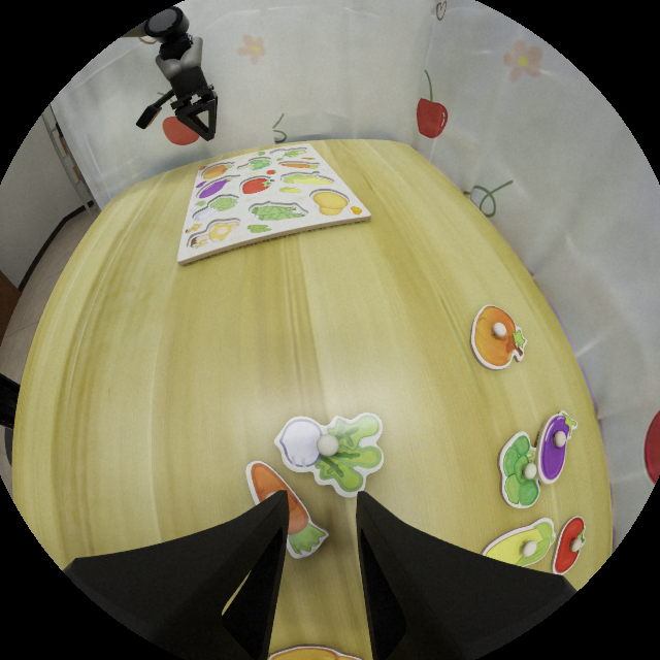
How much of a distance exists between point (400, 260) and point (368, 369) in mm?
121

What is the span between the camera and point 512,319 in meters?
0.197

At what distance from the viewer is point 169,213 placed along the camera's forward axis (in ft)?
0.965

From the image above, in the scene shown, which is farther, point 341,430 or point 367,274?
point 367,274

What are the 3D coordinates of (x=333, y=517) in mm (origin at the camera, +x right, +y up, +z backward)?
(2, -117, -125)

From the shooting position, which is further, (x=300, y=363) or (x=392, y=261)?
(x=392, y=261)

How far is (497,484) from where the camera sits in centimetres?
12.9

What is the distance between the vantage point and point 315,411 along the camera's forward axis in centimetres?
16.1

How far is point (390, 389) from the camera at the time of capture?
0.169m

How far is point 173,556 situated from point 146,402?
0.602 feet

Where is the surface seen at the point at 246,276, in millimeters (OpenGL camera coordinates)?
(-78, 50, -222)

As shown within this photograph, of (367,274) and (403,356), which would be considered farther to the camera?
(367,274)

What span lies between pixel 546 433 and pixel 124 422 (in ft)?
1.149

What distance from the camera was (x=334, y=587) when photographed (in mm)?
98

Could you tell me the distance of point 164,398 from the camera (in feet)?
0.528

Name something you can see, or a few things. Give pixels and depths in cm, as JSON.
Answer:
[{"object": "white vegetable puzzle board", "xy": [229, 219], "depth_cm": 26.4}]

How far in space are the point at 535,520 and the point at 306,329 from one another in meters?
0.252

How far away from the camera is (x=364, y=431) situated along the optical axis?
0.151 m
